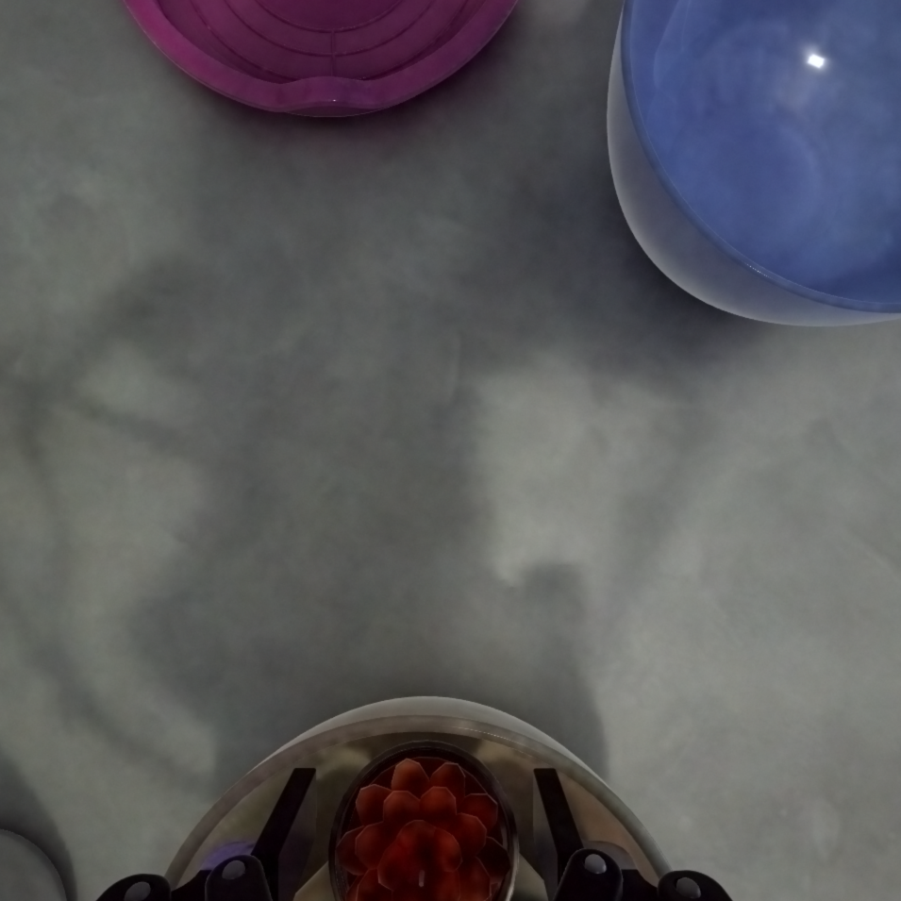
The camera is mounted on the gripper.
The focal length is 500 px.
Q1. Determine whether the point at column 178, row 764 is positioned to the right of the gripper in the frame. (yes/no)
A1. No

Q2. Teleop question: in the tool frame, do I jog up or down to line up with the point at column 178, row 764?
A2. It's down in the gripper's frame.

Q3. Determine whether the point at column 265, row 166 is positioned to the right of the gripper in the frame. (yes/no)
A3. No

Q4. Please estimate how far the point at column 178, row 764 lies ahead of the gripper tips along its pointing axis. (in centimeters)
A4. The point at column 178, row 764: 4.3 centimeters.

